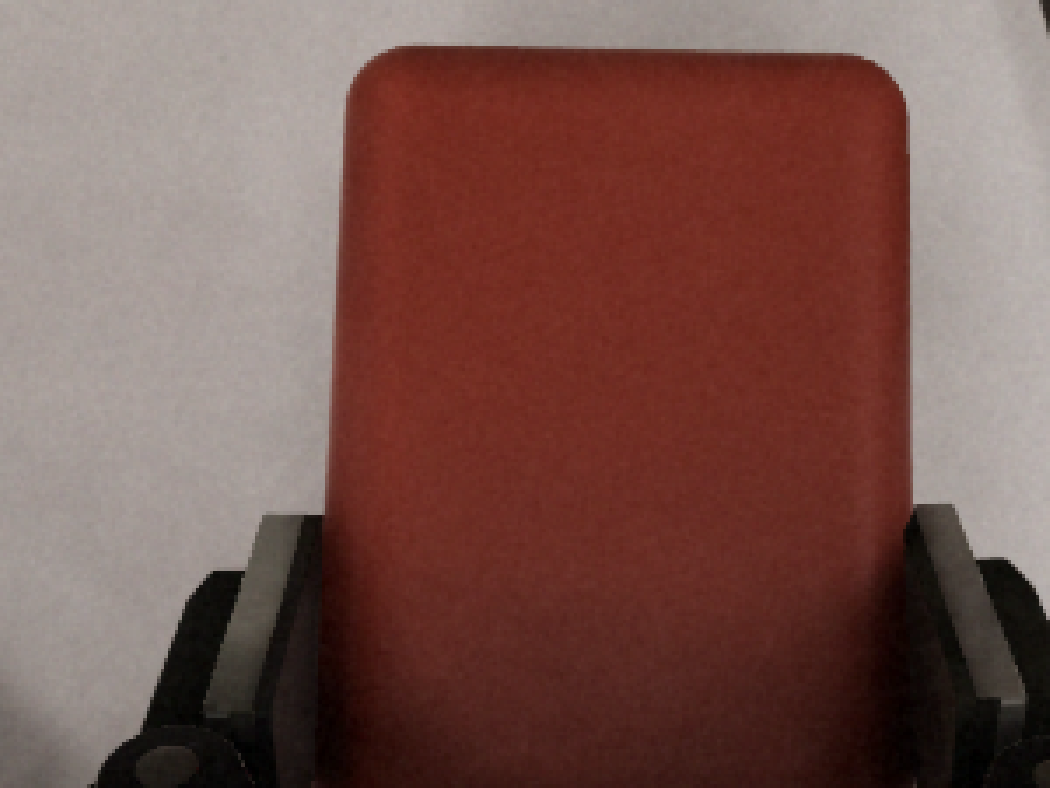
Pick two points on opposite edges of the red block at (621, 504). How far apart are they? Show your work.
True size ≈ 6.3 cm
Edges: (326, 499), (913, 510)
Apparent size = √((913 − 326)² + (510 − 499)²) = 587 px
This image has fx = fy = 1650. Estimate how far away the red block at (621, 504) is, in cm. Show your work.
Depth = focal length × true size / apparent size = 1650 × 6.3 / 587 = 17.7 cm
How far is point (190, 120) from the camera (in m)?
0.38
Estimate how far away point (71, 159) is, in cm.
38.2
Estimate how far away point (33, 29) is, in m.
0.39
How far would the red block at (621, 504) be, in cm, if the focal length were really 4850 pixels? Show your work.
Depth = focal length × true size / apparent size = 4850 × 6.3 / 587 = 52.1 cm
